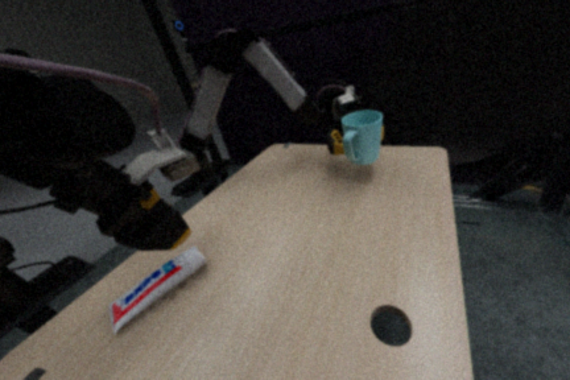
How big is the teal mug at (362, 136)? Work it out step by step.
Physical span ≈ 13.0 cm
Endpoints: (362, 110), (362, 164)
Span in the image = 164 − 110 = 54 px
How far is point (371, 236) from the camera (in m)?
0.42
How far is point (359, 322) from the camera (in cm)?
29.8
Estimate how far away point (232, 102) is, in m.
2.00
